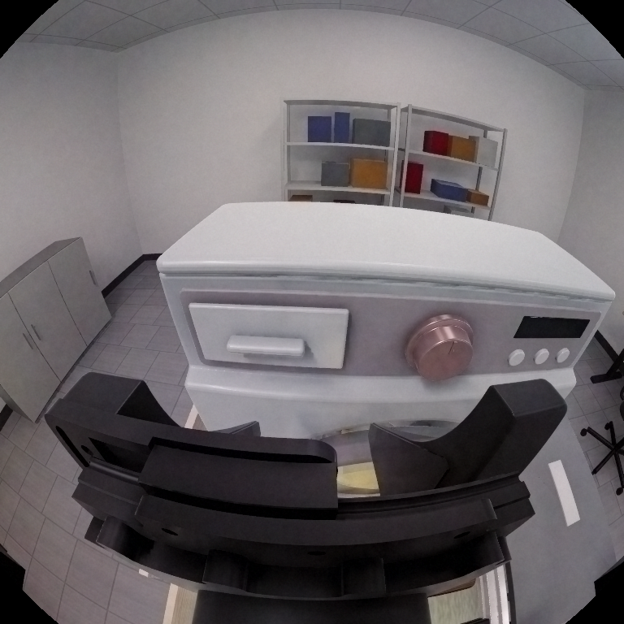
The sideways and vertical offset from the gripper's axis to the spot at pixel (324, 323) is 0.5 cm to the right and 4.9 cm up.
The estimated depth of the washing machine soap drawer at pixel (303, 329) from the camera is 16.9 cm.
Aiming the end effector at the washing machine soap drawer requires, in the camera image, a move up.
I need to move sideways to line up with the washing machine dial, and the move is 7.9 cm to the right.
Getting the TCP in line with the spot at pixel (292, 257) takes 1.3 cm to the left and 8.8 cm up.
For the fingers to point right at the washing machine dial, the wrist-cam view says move up.
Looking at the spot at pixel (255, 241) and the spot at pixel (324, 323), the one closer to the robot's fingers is the spot at pixel (324, 323).
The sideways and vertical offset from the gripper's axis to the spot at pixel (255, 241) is 3.9 cm to the left and 9.3 cm up.
